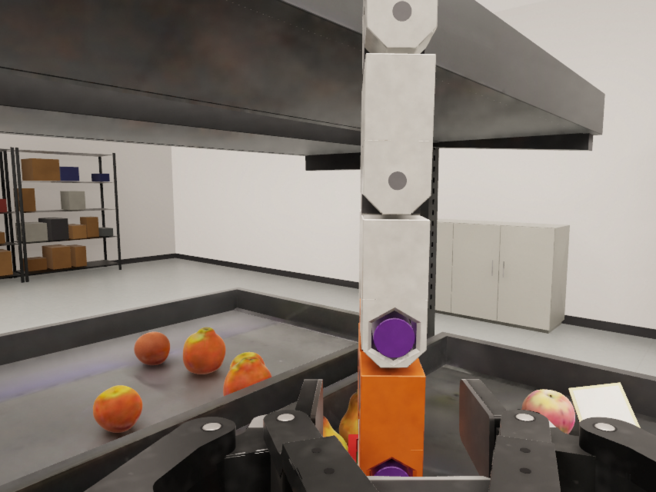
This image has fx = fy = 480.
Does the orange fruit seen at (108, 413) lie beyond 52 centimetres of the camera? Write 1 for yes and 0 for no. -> 1
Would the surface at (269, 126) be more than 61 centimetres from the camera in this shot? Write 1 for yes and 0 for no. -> 1
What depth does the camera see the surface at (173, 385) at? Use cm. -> 105.5 centimetres.
